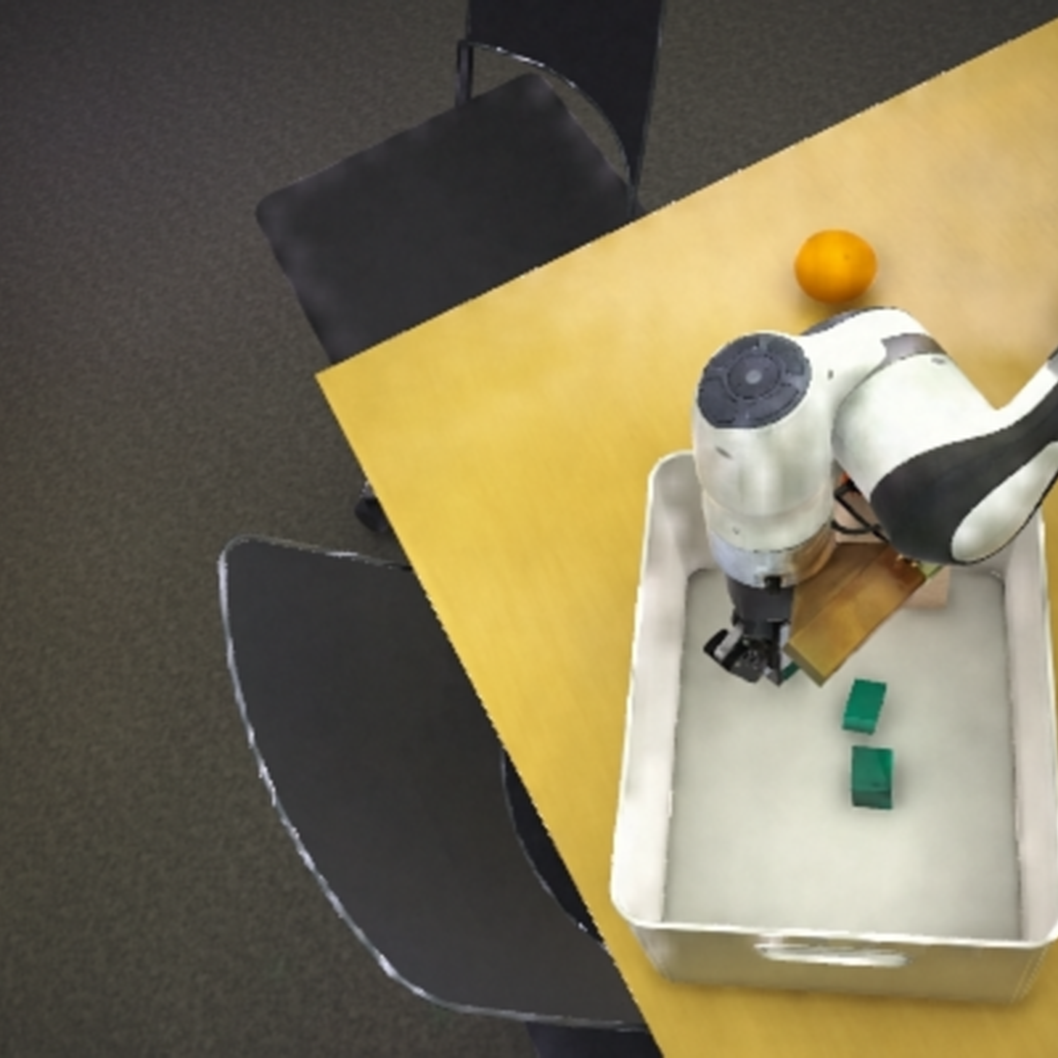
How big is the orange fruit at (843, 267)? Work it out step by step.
Real span ≈ 7.6 cm
Edges: (793, 267), (877, 267)
Apparent span = 877 - 793 = 84 px
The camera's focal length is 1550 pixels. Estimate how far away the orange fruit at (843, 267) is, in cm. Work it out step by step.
Depth = focal length · real span / apparent span = 1550 · 7.6 / 84 = 140.2 cm
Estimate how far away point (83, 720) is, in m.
2.577
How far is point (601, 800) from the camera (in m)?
1.232
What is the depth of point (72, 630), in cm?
268.3
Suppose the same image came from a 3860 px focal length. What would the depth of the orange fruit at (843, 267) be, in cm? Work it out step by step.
Depth = focal length · real span / apparent span = 3860 · 7.6 / 84 = 349.2 cm
